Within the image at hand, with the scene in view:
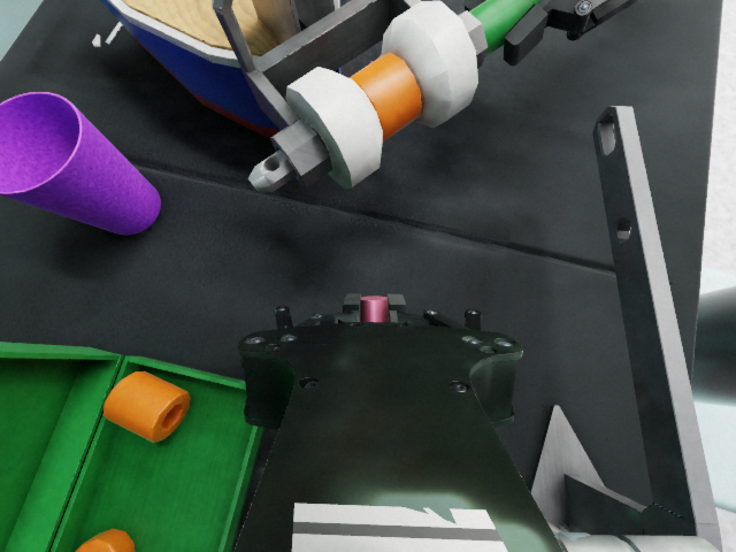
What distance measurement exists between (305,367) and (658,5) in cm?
42.3

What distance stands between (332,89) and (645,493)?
277mm

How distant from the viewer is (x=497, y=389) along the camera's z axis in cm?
10.1

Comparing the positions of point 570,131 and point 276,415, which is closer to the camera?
point 276,415

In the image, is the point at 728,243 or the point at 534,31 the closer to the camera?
the point at 534,31

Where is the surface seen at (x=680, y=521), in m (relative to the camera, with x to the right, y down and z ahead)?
(0.114, 0.089, 0.121)

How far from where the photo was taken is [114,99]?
285 mm

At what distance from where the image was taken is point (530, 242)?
0.237 meters

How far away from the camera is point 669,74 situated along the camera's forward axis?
269 mm

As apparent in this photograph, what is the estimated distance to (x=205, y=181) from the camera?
0.264 metres

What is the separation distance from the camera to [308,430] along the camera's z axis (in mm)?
64

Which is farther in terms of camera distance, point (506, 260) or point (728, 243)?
point (728, 243)

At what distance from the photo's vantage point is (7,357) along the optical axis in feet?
0.486

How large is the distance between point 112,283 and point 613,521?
0.332m

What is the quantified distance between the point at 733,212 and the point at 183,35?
1.465 m

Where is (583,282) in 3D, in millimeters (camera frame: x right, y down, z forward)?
(149, 4, 229)

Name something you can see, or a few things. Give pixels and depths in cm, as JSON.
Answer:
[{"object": "white faceted wheel", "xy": [343, 130], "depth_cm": 12.9}, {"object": "purple cup", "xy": [85, 162], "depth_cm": 18.1}, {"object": "long grey bar", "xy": [589, 511], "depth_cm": 17.2}, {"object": "orange hollow cylinder", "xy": [160, 406], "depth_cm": 18.8}]

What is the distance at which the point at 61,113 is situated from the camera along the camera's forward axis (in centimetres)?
19.7
